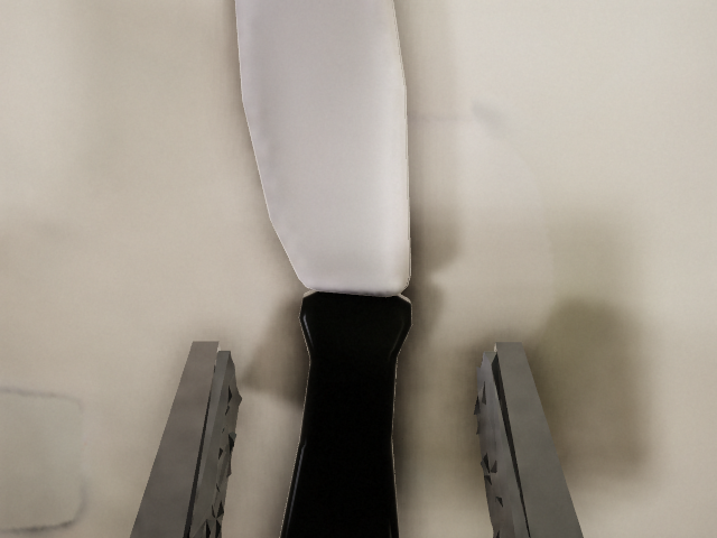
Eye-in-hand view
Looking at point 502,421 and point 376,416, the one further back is point 376,416.
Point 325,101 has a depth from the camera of 13 cm.
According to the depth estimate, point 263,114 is 13 cm from the camera.
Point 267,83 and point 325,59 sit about 1 cm from each other.
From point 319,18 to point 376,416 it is 7 cm.
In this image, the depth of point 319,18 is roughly 13 cm.
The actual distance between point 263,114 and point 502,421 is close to 6 cm.
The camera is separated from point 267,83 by 13 cm.
